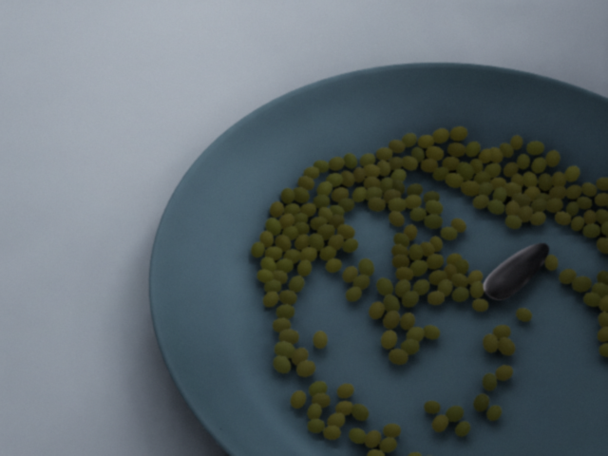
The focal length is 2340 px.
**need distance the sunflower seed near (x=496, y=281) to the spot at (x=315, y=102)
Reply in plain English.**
About 8.1 centimetres apart.

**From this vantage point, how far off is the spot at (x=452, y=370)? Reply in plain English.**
The depth is 66.7 centimetres.

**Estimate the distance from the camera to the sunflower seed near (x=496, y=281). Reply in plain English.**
Somewhere near 68.3 centimetres.

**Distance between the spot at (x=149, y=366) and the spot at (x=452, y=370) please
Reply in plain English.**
~8.6 centimetres

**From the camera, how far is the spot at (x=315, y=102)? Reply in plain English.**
I'd estimate 71.3 centimetres.

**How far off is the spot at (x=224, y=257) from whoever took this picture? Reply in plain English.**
68.1 centimetres, roughly.

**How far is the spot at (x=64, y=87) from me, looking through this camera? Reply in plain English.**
73.8 centimetres, roughly.

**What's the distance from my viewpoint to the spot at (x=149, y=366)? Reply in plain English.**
The camera is 66.7 centimetres from the spot at (x=149, y=366).

